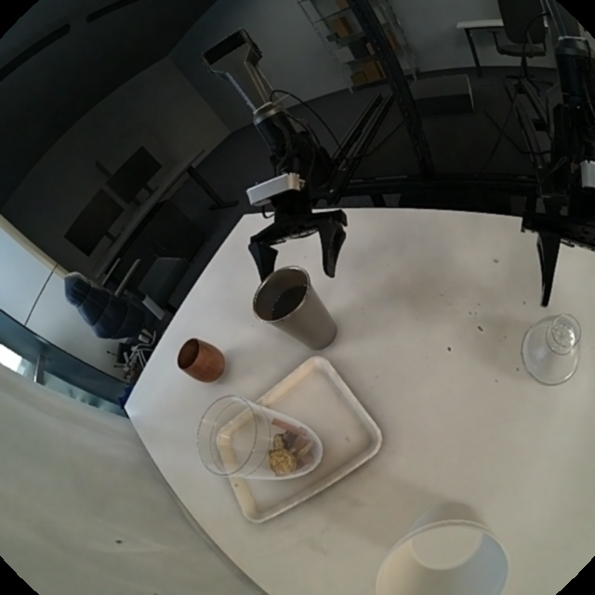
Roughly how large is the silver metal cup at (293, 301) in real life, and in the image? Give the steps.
Physical span ≈ 13.3 cm
Edges: (261, 283), (336, 325)
Span in pixels = sqrt((336 - 261)^2 + (325 - 283)^2) = 86 px
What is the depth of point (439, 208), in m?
0.757
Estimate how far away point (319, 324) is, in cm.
37.6
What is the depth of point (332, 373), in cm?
37.5
